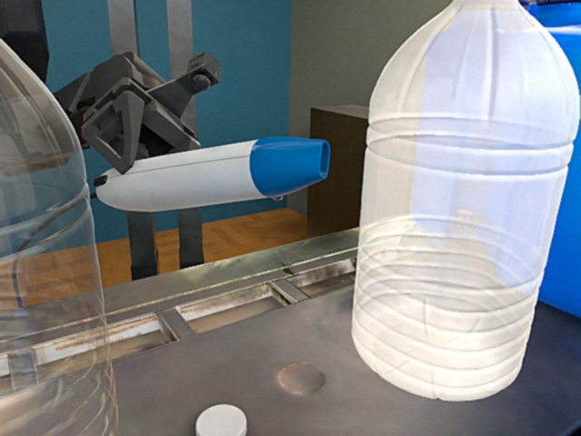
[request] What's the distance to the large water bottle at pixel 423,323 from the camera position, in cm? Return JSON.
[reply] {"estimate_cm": 43.8}
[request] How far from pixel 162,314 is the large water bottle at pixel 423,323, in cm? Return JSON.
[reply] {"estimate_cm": 34.6}
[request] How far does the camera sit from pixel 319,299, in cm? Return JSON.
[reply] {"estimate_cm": 66.2}
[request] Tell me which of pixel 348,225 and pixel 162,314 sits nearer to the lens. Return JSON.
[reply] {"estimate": "pixel 162,314"}
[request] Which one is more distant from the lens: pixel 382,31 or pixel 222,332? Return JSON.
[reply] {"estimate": "pixel 382,31"}
